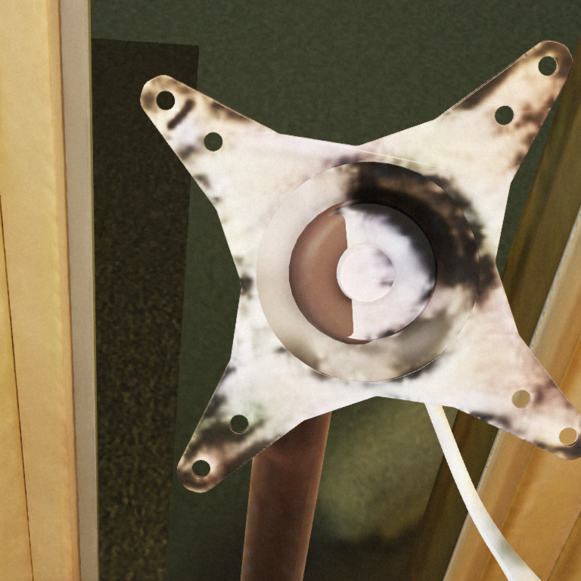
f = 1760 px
Distance of the stand seen at column 355, row 294 from the lens?
Answer: 45.4cm.
Work out how far the spot at pixel column 343, row 232 is from the camera's viewpoint.
Answer: 45.6cm.
depth from camera for the spot at pixel column 572, row 500
Answer: 112.0cm.
